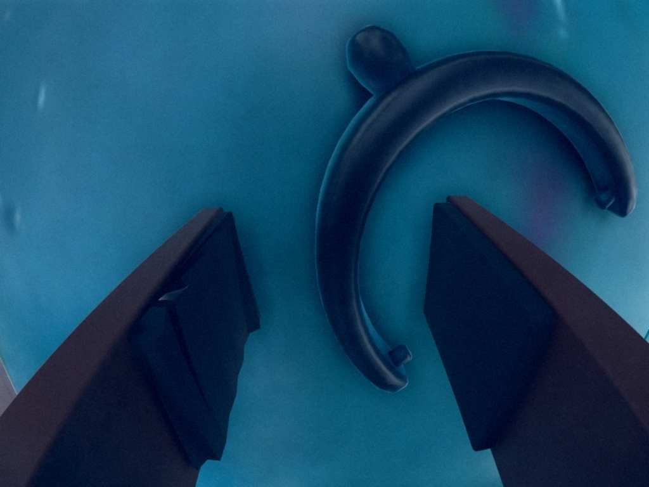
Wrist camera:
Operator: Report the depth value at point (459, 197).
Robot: 2.3 inches
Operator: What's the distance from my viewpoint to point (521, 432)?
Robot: 1.2 inches
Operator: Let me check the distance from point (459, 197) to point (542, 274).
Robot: 1.1 inches
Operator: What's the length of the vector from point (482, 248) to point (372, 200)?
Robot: 0.9 inches
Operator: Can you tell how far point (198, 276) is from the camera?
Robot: 1.6 inches
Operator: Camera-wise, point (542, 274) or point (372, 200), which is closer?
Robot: Point (542, 274)
